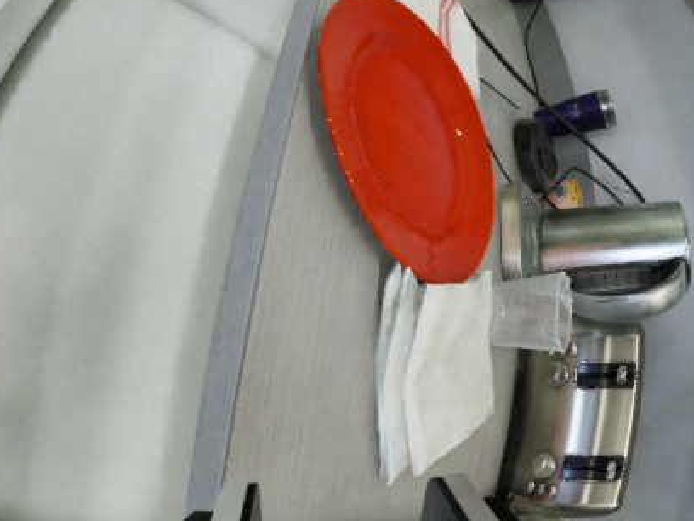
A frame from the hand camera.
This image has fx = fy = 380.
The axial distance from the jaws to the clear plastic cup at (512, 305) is twenty-seven centimetres.
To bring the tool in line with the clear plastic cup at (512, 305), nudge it right.
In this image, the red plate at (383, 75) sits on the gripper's right.
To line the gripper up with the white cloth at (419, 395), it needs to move seven centimetres right.
